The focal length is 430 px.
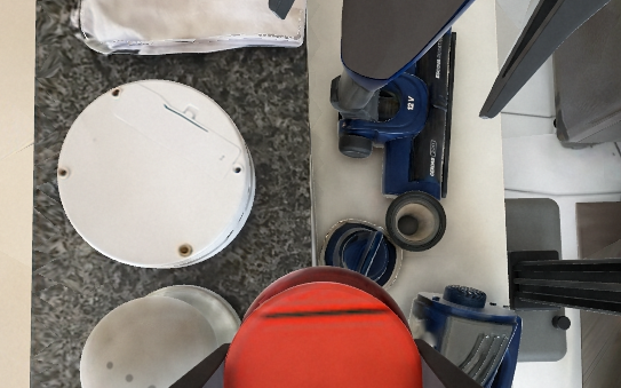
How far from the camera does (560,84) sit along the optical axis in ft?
4.57

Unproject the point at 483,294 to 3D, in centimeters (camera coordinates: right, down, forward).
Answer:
(18.9, 11.2, 45.5)

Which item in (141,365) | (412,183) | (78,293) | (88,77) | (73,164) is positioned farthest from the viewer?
(412,183)

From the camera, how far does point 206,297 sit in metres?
0.37

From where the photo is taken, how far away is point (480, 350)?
1.382 feet

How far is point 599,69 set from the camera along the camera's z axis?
120.0 cm

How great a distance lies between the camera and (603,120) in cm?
120.2

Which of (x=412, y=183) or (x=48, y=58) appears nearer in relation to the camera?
(x=48, y=58)

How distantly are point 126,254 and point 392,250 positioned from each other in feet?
1.01

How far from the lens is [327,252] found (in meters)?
0.53

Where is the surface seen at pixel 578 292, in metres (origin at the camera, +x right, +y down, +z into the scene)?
(0.539, 0.202, 0.830)

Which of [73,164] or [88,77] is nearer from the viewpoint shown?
[73,164]

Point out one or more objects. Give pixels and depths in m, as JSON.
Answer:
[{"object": "round filter", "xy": [413, 216], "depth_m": 0.541}]

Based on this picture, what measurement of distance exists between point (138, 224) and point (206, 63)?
6.73 inches

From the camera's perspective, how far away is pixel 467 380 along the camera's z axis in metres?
0.08

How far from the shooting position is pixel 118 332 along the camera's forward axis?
0.29 m

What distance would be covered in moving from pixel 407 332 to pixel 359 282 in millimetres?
31

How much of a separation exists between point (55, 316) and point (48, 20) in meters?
0.28
